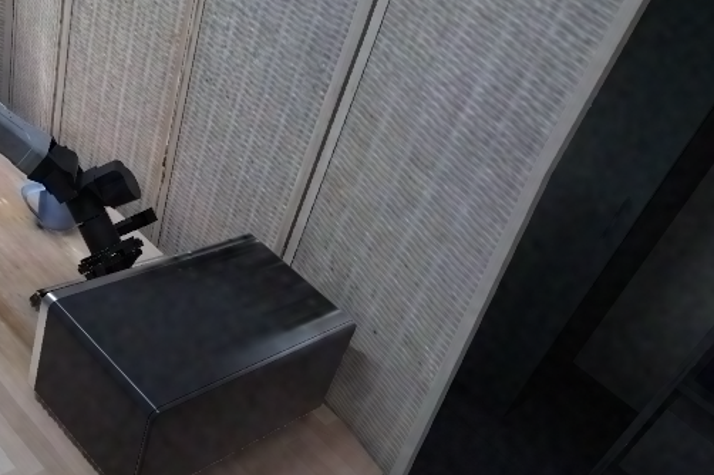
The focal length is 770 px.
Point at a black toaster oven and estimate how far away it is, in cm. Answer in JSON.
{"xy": [130, 350], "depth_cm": 106.7}
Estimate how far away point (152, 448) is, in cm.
104.9
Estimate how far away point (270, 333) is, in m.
1.179
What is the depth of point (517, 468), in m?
2.640
